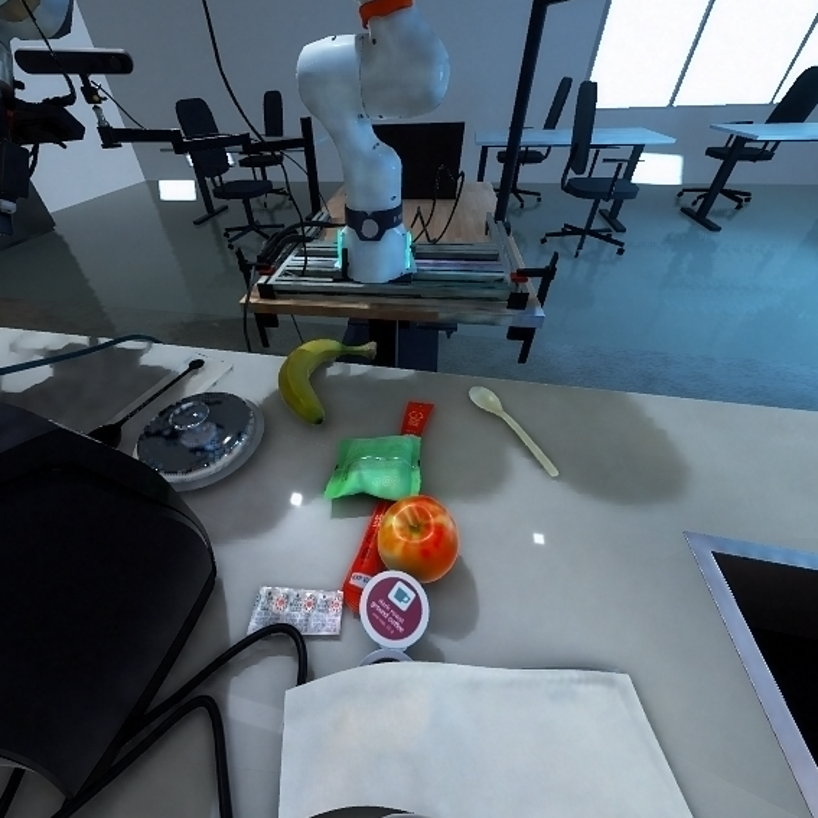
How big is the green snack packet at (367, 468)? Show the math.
True size ≈ 9.6 cm
Endpoints: (334, 468), (419, 468)
Apparent size = 419 − 334 = 85 px
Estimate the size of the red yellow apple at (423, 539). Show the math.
True size ≈ 6.6 cm
Endpoints: (380, 521), (457, 553)
Apparent size = √((457 − 380)² + (553 − 521)²) = 83 px
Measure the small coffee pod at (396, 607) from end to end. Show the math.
True size ≈ 5.0 cm
Endpoints: (367, 633), (421, 585)
Apparent size = √((421 − 367)² + (633 − 585)²) = 72 px
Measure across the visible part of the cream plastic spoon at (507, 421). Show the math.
True size ≈ 14.9 cm
Endpoints: (472, 386), (558, 472)
Apparent size = √((558 − 472)² + (472 − 386)²) = 122 px
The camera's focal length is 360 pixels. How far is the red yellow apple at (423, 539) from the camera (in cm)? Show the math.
Distance from the camera = focal length × true size ÷ apparent size = 360 × 6.6 ÷ 83 = 28.6 cm
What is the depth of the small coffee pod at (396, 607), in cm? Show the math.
Distance from the camera = focal length × true size ÷ apparent size = 360 × 5.0 ÷ 72 = 25.0 cm
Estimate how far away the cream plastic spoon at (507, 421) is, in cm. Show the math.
Distance from the camera = focal length × true size ÷ apparent size = 360 × 14.9 ÷ 122 = 44.0 cm
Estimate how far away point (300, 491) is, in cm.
39.2
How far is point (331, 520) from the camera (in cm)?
36.5
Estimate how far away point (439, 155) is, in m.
1.248
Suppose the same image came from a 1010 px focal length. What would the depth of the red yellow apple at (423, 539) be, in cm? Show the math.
Distance from the camera = focal length × true size ÷ apparent size = 1010 × 6.6 ÷ 83 = 80.3 cm
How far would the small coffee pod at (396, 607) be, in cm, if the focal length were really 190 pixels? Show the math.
Distance from the camera = focal length × true size ÷ apparent size = 190 × 5.0 ÷ 72 = 13.2 cm
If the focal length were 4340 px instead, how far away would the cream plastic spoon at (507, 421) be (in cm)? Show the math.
Distance from the camera = focal length × true size ÷ apparent size = 4340 × 14.9 ÷ 122 = 530.0 cm
